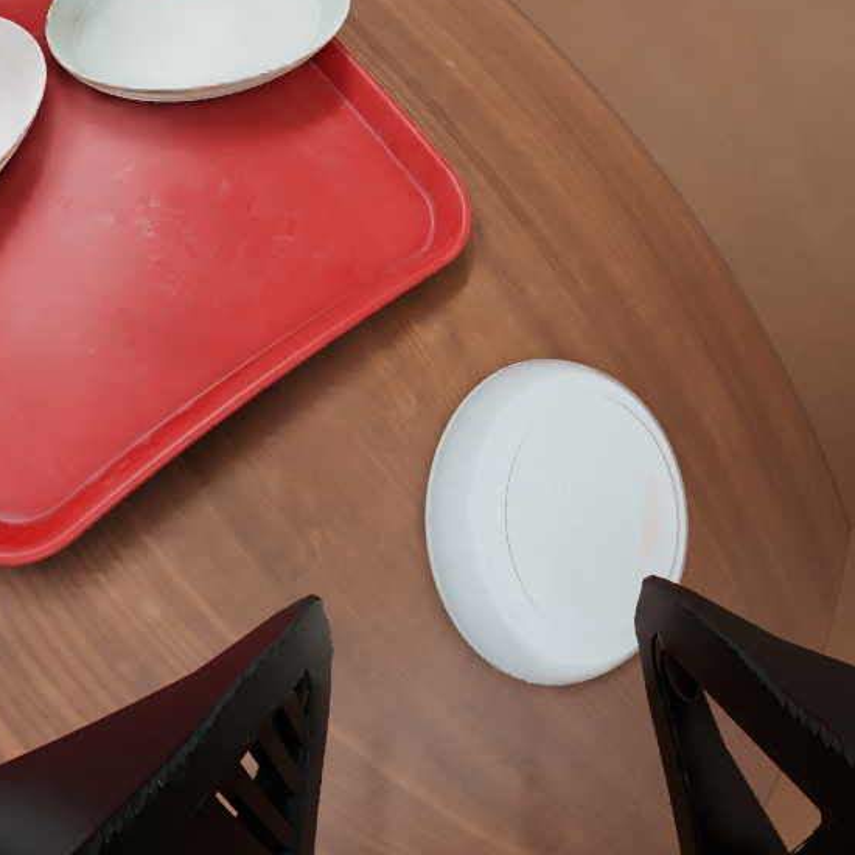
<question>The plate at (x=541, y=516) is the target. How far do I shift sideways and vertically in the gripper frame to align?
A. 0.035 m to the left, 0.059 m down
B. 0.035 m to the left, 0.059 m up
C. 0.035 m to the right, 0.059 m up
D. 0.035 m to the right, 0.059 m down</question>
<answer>D</answer>
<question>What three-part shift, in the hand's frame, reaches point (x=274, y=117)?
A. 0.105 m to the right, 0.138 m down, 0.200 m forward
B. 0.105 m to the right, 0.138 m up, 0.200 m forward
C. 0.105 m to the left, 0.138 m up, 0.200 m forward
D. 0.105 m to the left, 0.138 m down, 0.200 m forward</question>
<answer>C</answer>
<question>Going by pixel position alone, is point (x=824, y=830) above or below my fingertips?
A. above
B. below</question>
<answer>B</answer>
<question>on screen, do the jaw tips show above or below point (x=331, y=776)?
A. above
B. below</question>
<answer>A</answer>
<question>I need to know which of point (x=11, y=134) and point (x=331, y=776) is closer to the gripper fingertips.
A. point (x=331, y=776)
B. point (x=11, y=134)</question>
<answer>A</answer>
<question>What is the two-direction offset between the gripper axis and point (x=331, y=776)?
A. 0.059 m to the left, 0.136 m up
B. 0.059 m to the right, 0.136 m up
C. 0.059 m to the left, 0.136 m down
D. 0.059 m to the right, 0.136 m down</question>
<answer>C</answer>
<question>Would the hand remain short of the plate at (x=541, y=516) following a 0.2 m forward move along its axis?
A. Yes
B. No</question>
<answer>B</answer>
